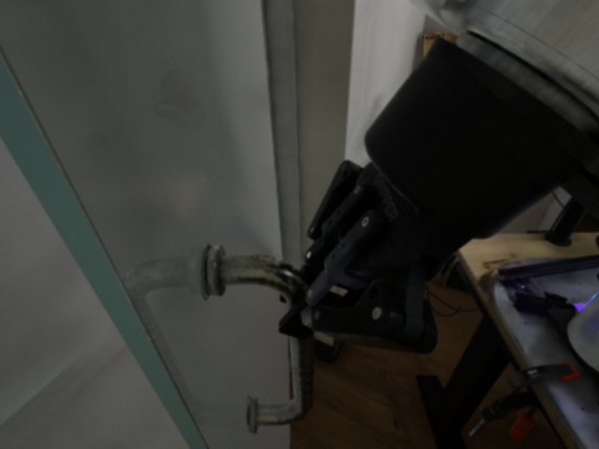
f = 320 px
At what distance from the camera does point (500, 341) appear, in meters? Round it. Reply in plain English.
Its depth is about 0.64 m.
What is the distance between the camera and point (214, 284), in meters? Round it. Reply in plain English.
The depth is 0.18 m.
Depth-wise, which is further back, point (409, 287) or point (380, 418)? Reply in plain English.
Point (380, 418) is the farther one.
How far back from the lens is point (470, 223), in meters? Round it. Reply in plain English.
Approximately 0.12 m.
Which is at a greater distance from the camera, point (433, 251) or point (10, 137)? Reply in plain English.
I think point (433, 251).
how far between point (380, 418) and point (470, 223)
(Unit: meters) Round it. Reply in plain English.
That's roughly 1.32 m.
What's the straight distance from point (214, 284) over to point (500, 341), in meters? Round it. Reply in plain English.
My estimate is 0.67 m.
